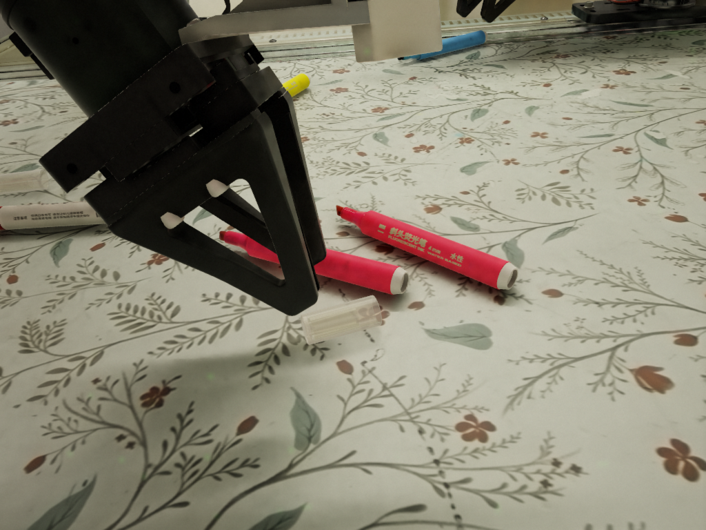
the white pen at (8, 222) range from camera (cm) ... 37.5
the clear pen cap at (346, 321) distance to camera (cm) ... 26.6
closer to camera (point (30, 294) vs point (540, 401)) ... point (540, 401)
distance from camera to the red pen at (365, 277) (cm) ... 29.6
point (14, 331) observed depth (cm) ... 29.7
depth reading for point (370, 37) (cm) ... 19.8
